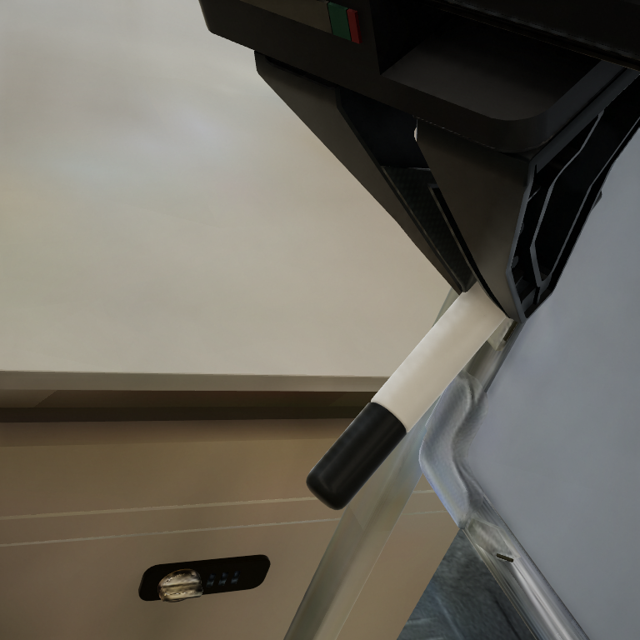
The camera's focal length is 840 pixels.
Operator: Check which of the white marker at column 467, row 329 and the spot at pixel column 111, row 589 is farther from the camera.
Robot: the spot at pixel column 111, row 589
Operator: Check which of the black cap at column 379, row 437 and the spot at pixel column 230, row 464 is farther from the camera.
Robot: the spot at pixel column 230, row 464
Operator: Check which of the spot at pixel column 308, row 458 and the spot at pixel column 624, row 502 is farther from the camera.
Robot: the spot at pixel column 308, row 458
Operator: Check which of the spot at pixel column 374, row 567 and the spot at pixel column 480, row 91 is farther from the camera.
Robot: the spot at pixel column 374, row 567
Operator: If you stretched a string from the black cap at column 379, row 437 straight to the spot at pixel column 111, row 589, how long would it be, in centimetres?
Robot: 33.4 cm
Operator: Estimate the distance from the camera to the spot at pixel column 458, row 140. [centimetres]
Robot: 12.1 cm
